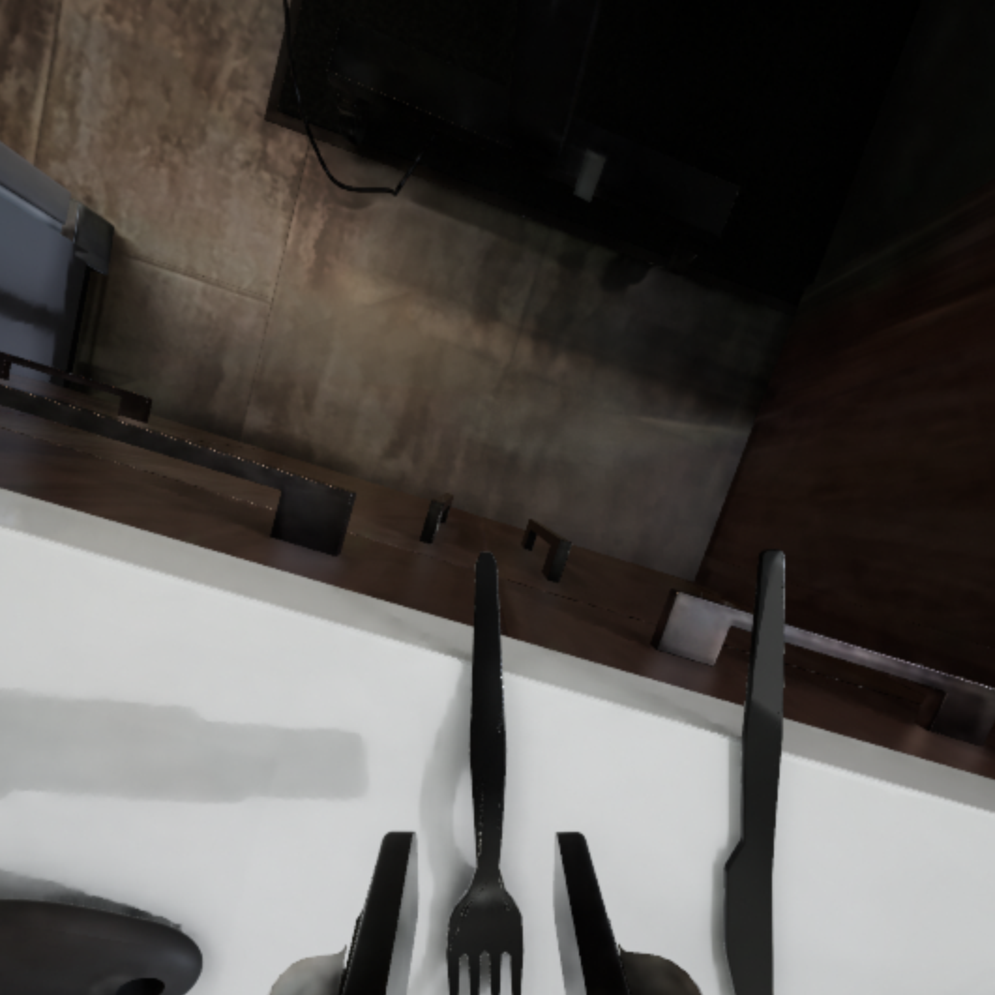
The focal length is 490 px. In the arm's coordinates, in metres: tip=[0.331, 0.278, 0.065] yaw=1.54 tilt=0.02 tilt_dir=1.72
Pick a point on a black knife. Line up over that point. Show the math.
Black knife: at (754, 958)
Spot straight below the gripper: (483, 800)
Gap right in the image ≈ 0.084 m
Gap up in the image ≈ -0.059 m
Image right, in the arm's axes = (cos(yaw), sin(yaw)) = (cos(1.54), sin(1.54)) = (0.031, 1.000)
Image up, in the arm's axes = (-sin(yaw), cos(yaw)) = (-1.000, 0.031)
Move = gap right × image right + gap up × image up = 0.084 × (0.031, 1.000) + (-0.059) × (-1.000, 0.031) = (0.062, 0.082) m
Goal = tip + move = (0.331, 0.278) + (0.062, 0.082) = (0.393, 0.360) m
Distance to move = √(0.062² + 0.082²) = 0.103 m
Lined up to begin with (within 0.02 m)? 0.103 ≥ 0.02, so no
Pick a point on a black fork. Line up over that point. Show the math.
Black fork: at (491, 917)
Spot straight below the gripper: (483, 800)
Gap right in the image ≈ 0.002 m
Gap up in the image ≈ -0.044 m
Image right, in the arm's axes = (cos(yaw), sin(yaw)) = (cos(1.54), sin(1.54)) = (0.031, 1.000)
Image up, in the arm's axes = (-sin(yaw), cos(yaw)) = (-1.000, 0.031)
Move = gap right × image right + gap up × image up = 0.002 × (0.031, 1.000) + (-0.044) × (-1.000, 0.031) = (0.044, 0.001) m
Goal = tip + move = (0.331, 0.278) + (0.044, 0.001) = (0.375, 0.279) m
Distance to move = √(0.044² + 0.001²) = 0.044 m
Lined up to begin with (within 0.02 m)? 0.044 ≥ 0.02, so no
